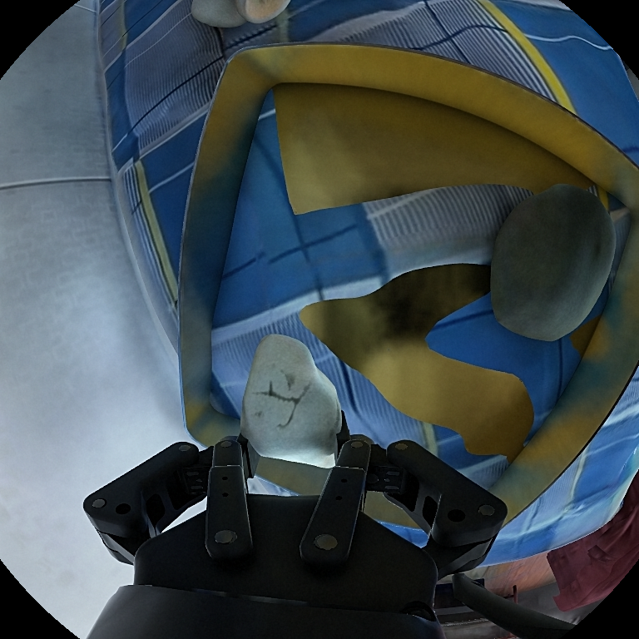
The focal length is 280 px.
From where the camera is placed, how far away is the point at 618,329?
0.340ft

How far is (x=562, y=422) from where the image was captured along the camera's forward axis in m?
0.137

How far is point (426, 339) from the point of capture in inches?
6.73

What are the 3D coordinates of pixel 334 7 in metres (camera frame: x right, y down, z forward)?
(0.011, -0.228, 0.107)

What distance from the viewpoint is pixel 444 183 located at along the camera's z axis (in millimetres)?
137

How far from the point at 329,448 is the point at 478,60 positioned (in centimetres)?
25.5

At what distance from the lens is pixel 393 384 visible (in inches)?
7.41

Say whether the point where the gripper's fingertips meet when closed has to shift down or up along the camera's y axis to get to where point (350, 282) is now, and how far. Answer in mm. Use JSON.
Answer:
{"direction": "up", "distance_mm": 87}

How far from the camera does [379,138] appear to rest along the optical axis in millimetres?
139

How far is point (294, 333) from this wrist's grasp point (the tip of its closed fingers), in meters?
0.068

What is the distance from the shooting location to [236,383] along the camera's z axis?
0.732 feet

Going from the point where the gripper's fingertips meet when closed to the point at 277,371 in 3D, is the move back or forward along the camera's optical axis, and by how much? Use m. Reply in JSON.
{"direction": "back", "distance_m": 0.035}

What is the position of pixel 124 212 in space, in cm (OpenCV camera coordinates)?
(-18.0, -9.9, 19.6)

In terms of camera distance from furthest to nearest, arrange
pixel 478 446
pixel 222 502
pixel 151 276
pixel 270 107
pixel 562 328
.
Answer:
pixel 151 276
pixel 478 446
pixel 270 107
pixel 562 328
pixel 222 502

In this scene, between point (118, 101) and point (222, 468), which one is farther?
point (118, 101)

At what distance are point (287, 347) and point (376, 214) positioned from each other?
94 millimetres

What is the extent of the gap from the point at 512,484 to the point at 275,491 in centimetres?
24.1

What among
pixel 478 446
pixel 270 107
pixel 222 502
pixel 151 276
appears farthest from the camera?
pixel 151 276

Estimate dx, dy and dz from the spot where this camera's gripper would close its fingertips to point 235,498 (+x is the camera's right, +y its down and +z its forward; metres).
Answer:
(-0.012, -0.009, -0.086)

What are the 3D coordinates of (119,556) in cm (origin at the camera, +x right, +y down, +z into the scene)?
(-6.9, 8.2, 5.1)

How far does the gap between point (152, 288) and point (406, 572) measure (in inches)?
10.05

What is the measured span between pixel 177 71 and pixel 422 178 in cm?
22.6

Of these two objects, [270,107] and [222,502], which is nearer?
[222,502]

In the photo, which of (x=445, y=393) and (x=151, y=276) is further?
(x=151, y=276)

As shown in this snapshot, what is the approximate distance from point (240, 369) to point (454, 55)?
0.283 m

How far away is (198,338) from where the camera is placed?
0.619ft

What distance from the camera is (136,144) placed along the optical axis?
0.173 metres
